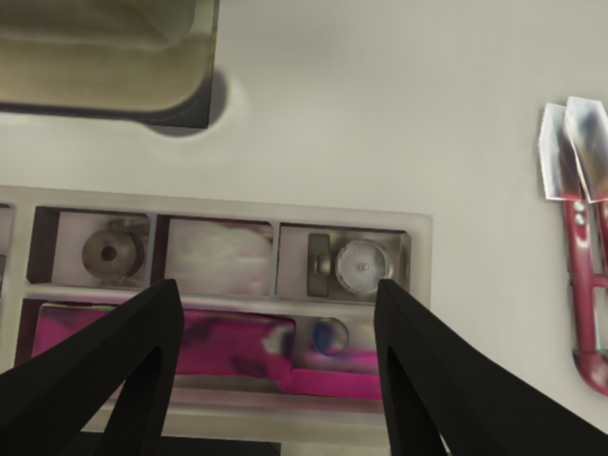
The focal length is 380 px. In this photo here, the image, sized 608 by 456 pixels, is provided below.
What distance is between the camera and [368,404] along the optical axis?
0.479ft

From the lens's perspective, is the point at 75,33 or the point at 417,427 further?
the point at 75,33

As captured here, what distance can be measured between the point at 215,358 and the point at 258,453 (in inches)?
22.76

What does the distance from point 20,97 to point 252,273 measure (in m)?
0.111

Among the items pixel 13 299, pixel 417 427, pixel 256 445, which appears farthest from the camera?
pixel 256 445

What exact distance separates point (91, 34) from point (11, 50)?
0.032 m

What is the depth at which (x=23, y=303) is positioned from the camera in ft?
0.453

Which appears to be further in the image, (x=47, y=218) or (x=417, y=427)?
(x=47, y=218)

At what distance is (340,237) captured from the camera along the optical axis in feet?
0.518

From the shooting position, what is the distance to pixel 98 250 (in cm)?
14.6

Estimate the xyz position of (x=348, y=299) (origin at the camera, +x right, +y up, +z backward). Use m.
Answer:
(0.018, -0.029, -0.155)

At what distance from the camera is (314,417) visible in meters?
0.136

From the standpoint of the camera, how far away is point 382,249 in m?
0.147

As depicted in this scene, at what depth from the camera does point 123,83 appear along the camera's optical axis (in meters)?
0.147

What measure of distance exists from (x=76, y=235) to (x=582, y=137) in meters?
0.201

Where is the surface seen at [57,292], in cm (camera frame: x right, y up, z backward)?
(-9.0, -2.3, -13.8)

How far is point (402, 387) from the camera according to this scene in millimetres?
76
